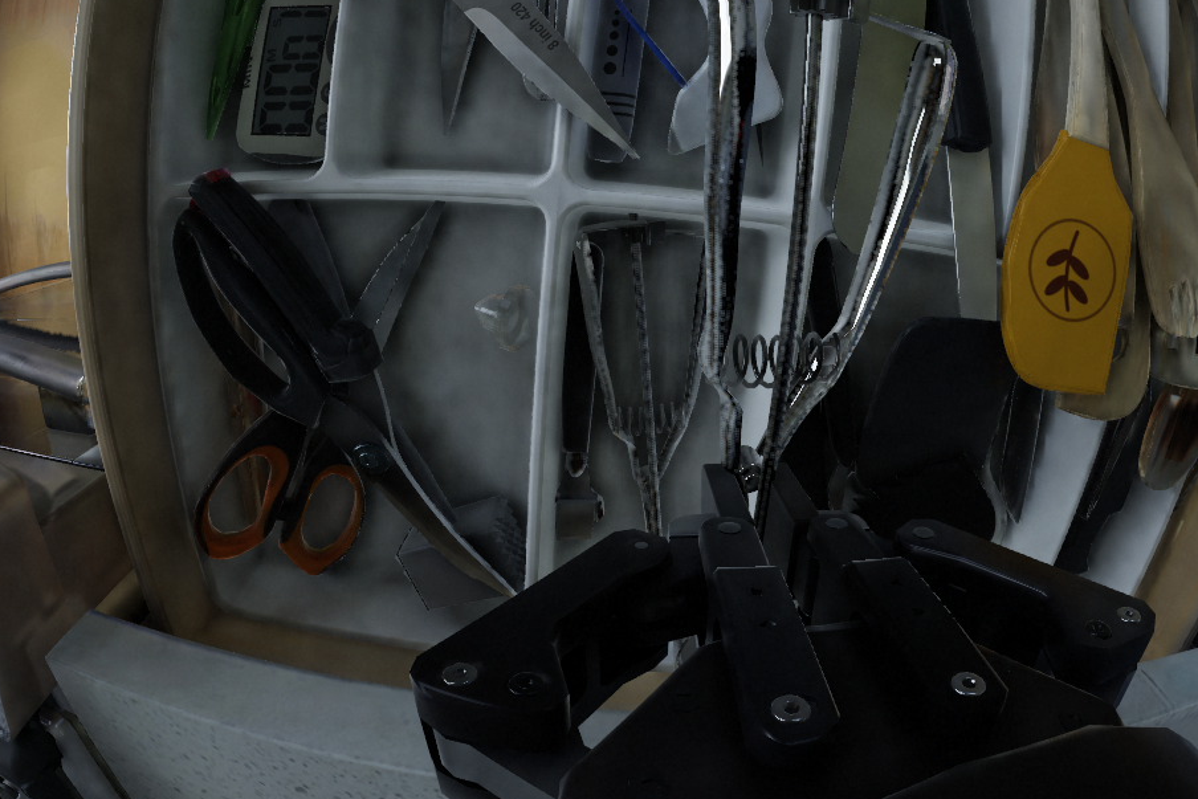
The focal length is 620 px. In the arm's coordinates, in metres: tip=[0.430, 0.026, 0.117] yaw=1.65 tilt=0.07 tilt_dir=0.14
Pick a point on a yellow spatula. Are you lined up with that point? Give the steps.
Yellow spatula: pixel (1054, 330)
Where the gripper would land: (696, 376)
Offset right in the image ≈ 0.149 m
Offset up in the image ≈ 0.038 m
Image right, in the arm's axes = (cos(yaw), sin(yaw)) = (cos(1.65), sin(1.65)) = (-0.079, 0.997)
Image up, in the arm's axes = (-sin(yaw), cos(yaw)) = (-0.997, -0.079)
Move = offset right * image right + offset up * image up = 0.149 * (-0.079, 0.997) + 0.038 * (-0.997, -0.079) = (-0.050, 0.146) m
Goal = tip + move = (0.430, 0.026) + (-0.050, 0.146) = (0.380, 0.172) m
Distance to move = sqrt((-0.050)^2 + 0.146^2) = 0.154 m
Lined up (within 0.02 m)? 0.154 >= 0.02, so no
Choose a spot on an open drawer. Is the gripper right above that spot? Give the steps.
Open drawer: pixel (122, 207)
Where the gripper would land: (696, 376)
Offset right in the image ≈ -0.250 m
Offset up in the image ≈ 0.093 m
Image right, in the arm's axes = (cos(yaw), sin(yaw)) = (cos(1.65), sin(1.65)) = (-0.079, 0.997)
Image up, in the arm's axes = (-sin(yaw), cos(yaw)) = (-0.997, -0.079)
Move = offset right * image right + offset up * image up = -0.250 * (-0.079, 0.997) + 0.093 * (-0.997, -0.079) = (-0.073, -0.257) m
Goal = tip + move = (0.430, 0.026) + (-0.073, -0.257) = (0.357, -0.231) m
Distance to move = sqrt((-0.073)^2 + (-0.257)^2) = 0.267 m
Lined up (within 0.02 m)? 0.267 >= 0.02, so no
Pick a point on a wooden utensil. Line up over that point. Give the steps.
Wooden utensil: pixel (1168, 213)
Where the gripper would land: (696, 376)
Offset right in the image ≈ 0.218 m
Offset up in the image ≈ 0.099 m
Image right, in the arm's axes = (cos(yaw), sin(yaw)) = (cos(1.65), sin(1.65)) = (-0.079, 0.997)
Image up, in the arm's axes = (-sin(yaw), cos(yaw)) = (-0.997, -0.079)
Move = offset right * image right + offset up * image up = 0.218 * (-0.079, 0.997) + 0.099 * (-0.997, -0.079) = (-0.116, 0.210) m
Goal = tip + move = (0.430, 0.026) + (-0.116, 0.210) = (0.314, 0.236) m
Distance to move = sqrt((-0.116)^2 + 0.210^2) = 0.240 m
Lined up to begin with (within 0.02 m)? 0.240 >= 0.02, so no
